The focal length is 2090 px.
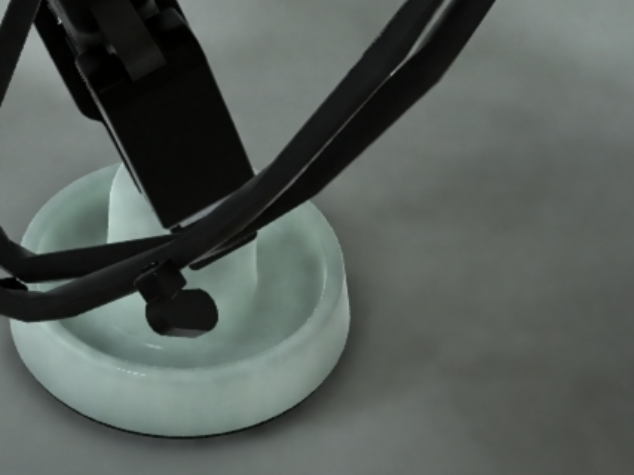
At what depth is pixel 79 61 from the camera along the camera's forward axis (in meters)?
0.496

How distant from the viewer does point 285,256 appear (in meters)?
0.651

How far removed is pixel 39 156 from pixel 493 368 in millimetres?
171

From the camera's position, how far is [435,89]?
0.735m

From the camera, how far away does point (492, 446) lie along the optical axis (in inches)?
24.05

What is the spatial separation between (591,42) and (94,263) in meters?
0.439

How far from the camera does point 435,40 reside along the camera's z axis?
0.309m

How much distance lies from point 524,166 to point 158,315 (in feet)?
1.311

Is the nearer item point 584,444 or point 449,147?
point 584,444

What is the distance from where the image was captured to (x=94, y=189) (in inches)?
25.64

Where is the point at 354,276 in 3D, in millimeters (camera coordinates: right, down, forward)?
(12, 12, 660)

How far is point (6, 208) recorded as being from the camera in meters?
0.673

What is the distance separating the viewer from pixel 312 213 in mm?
646

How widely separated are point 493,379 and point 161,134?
17.3 cm

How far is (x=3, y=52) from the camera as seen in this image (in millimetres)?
407

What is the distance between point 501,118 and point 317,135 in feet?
1.388

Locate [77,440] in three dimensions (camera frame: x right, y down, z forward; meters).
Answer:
(-0.069, 0.058, 0.601)

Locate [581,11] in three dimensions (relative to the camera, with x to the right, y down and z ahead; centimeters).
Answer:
(9.8, -8.4, 77.6)

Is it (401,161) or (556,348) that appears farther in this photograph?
(401,161)

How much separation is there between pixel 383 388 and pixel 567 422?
55 mm
